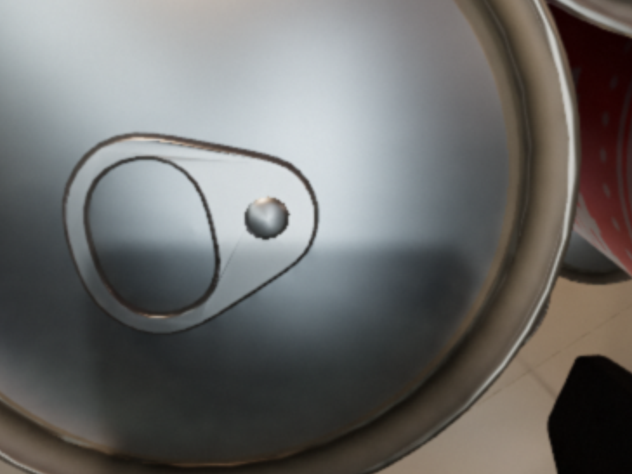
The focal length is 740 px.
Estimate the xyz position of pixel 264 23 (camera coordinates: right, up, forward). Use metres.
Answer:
(-0.005, 0.020, 0.072)

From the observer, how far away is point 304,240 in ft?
0.259

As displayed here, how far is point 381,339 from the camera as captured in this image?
88 mm

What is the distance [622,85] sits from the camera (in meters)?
0.131

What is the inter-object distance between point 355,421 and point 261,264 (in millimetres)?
27

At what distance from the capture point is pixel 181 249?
0.257 ft

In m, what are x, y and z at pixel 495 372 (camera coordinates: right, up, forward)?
(0.020, -0.016, 0.089)

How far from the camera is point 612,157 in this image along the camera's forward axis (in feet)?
0.437

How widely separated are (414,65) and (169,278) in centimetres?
3.4

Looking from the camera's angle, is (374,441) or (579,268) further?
(579,268)

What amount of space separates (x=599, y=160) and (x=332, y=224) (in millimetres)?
75

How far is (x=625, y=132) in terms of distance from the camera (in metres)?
0.129

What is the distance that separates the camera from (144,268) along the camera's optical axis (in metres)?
0.079

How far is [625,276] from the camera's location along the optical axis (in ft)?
1.188

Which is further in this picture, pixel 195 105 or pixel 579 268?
pixel 579 268

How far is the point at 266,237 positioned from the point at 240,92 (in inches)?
0.60

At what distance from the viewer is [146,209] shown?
0.076 metres

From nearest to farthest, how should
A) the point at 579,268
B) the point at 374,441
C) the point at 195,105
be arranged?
the point at 195,105, the point at 374,441, the point at 579,268

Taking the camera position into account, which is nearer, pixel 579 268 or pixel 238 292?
pixel 238 292

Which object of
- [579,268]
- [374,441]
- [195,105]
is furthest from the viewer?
[579,268]

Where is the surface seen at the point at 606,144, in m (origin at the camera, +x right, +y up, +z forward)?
(0.048, 0.015, 0.135)

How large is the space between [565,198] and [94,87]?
50mm
